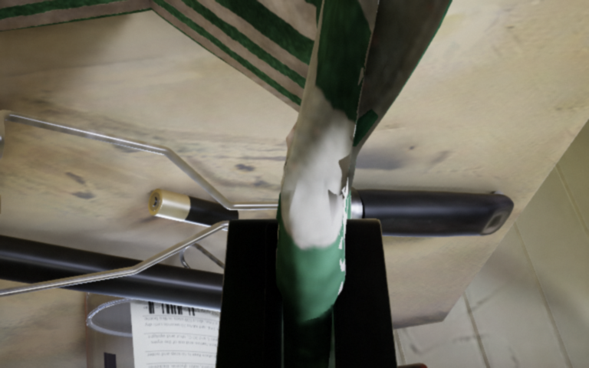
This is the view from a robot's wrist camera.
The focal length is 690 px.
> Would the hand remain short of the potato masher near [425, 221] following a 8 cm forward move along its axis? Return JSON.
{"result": true}
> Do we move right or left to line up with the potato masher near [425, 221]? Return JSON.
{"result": "right"}
